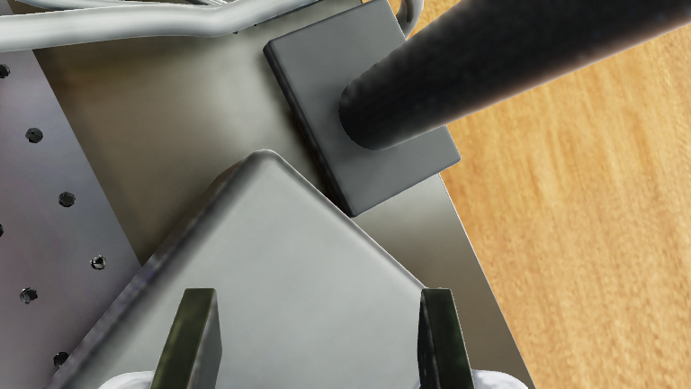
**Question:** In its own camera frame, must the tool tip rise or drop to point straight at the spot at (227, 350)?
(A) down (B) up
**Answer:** (A) down

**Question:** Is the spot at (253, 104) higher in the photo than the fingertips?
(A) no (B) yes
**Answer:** (B) yes

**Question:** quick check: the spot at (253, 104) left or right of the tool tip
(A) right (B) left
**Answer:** (B) left

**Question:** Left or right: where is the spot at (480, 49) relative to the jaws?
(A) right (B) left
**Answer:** (A) right

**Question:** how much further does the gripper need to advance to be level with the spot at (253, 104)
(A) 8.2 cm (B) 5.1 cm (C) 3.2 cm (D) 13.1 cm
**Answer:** (D) 13.1 cm

